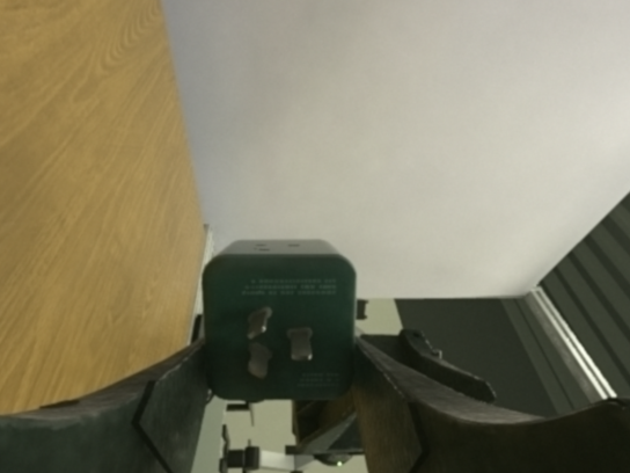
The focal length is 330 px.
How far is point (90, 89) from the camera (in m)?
0.255
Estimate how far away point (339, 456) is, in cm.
32.4
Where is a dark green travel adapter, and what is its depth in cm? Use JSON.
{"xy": [264, 317], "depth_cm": 11.2}
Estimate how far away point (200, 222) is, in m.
0.666
